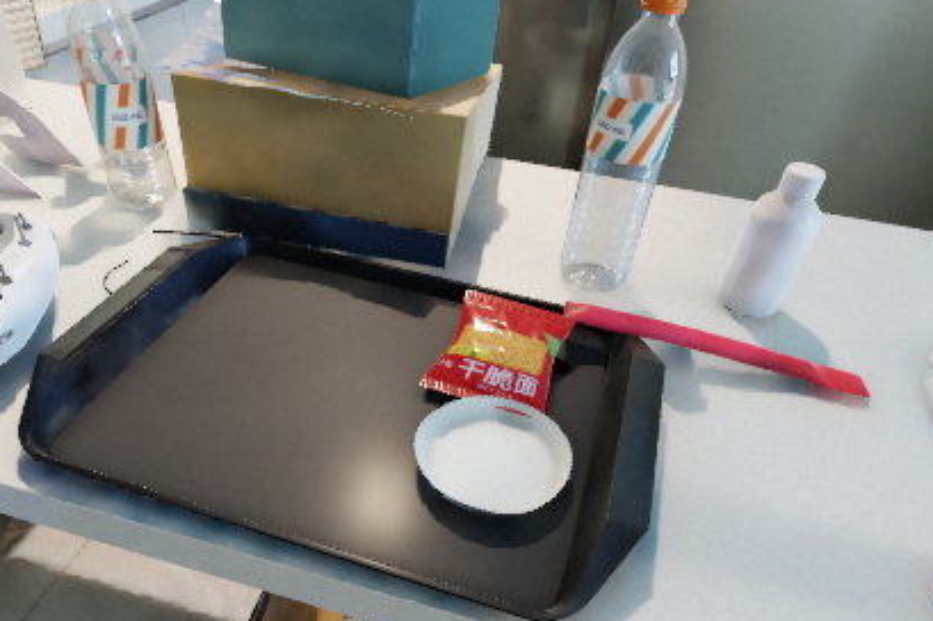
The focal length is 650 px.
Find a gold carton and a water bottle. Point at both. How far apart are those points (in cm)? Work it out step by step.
Gold carton: at (402, 176), depth ≈ 58.3 cm
Water bottle: at (90, 26), depth ≈ 55.9 cm
Offset across the image ≈ 29.4 cm
Depth offset = 58.3 - 55.9 = 2.4 cm
Distance = √(offset across the image² + depth offset²) = √(29.4² + 2.4²) = 29.5 cm
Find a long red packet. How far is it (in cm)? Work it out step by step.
Pixel: (706, 345)
Opposite edges: (563, 306), (866, 385)
Size in the image = √((866 - 563)² + (385 - 306)²) = 313 px
True size ≈ 25.4 cm
Depth = focal length × true size / size in the image = 650 × 25.4 / 313 = 52.7 cm
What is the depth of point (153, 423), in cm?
45.6
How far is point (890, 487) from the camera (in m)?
0.457
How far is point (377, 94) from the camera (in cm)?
57.6
